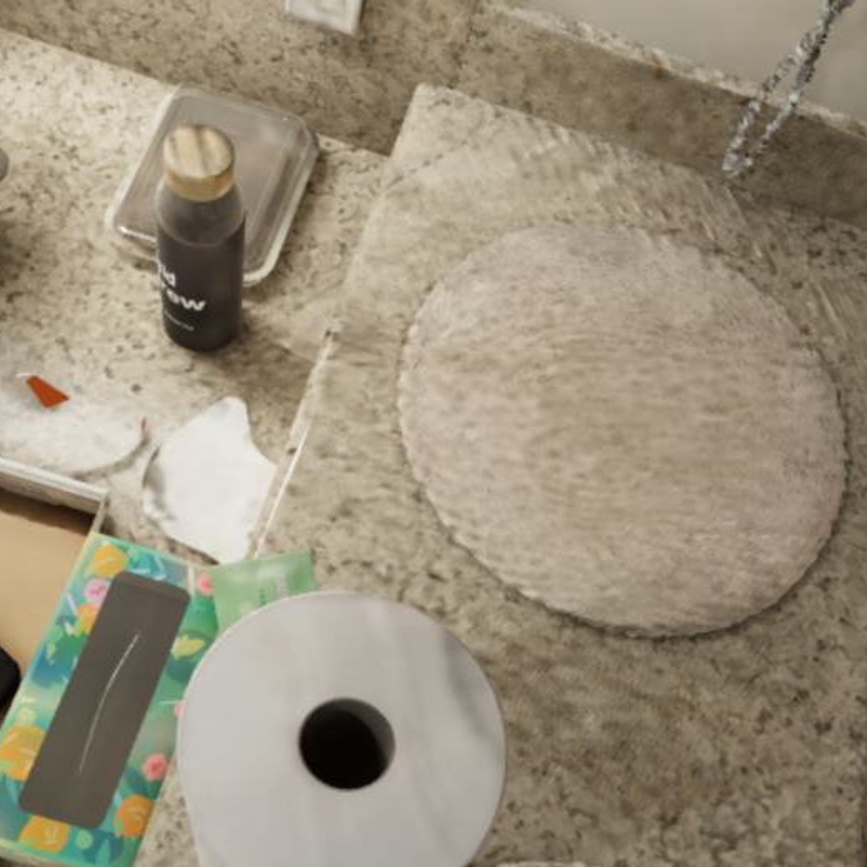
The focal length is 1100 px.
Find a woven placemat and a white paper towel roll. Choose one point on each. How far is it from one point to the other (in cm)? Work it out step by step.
Woven placemat: pixel (684, 379), depth ≈ 95.1 cm
White paper towel roll: pixel (329, 839), depth ≈ 46.7 cm
Difference across the image ≈ 33.9 cm
Depth difference = 95.1 - 46.7 = 48.4 cm
Distance = sqrt(difference across the image^2 + depth difference^2) = sqrt(33.9^2 + 48.4^2) = 59.1 cm
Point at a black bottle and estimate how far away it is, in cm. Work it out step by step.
Position in the image: (199, 257)
Edge pixels: (158, 262), (243, 262)
Span in the image = 243 - 158 = 85 px
Actual span ≈ 6.8 cm
Distance = focal length * actual span / span in the image = 1100 * 6.8 / 85 = 88.0 cm
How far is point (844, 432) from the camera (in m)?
0.969
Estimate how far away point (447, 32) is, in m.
0.984
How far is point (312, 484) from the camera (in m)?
0.842
